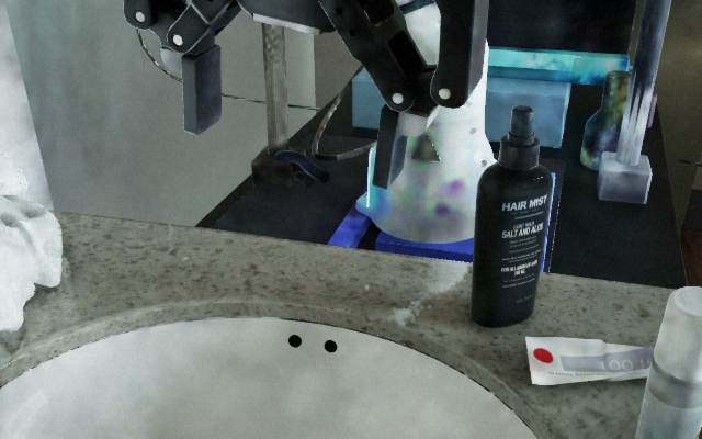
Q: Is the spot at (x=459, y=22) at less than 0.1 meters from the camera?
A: No.
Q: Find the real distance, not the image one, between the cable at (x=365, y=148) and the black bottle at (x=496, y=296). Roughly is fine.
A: 0.48 meters.
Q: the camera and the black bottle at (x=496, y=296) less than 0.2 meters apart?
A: No.
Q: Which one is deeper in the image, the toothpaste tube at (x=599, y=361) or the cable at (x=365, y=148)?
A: The cable.
